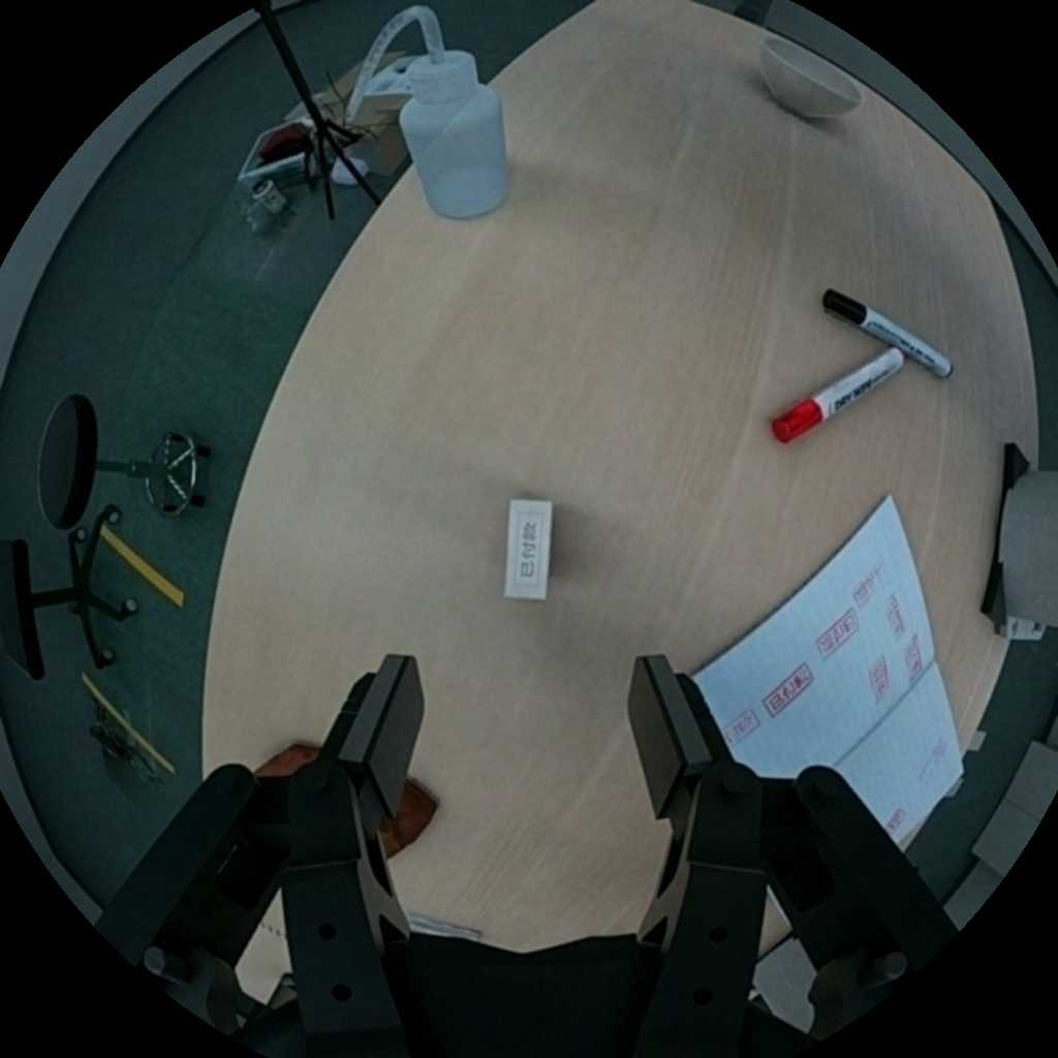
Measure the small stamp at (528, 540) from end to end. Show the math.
Actual size ≈ 3.4 cm
Edges: (525, 598), (531, 500)
Apparent size = √((531 − 525)² + (598 − 500)²) = 98 px
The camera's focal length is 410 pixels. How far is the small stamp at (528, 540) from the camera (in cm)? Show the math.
Distance from the camera = focal length × actual size / apparent size = 410 × 3.4 / 98 = 14.2 cm
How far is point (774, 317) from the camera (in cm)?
19.9
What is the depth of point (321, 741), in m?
0.211
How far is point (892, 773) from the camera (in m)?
0.188
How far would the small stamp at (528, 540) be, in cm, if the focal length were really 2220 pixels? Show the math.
Distance from the camera = focal length × actual size / apparent size = 2220 × 3.4 / 98 = 77.0 cm
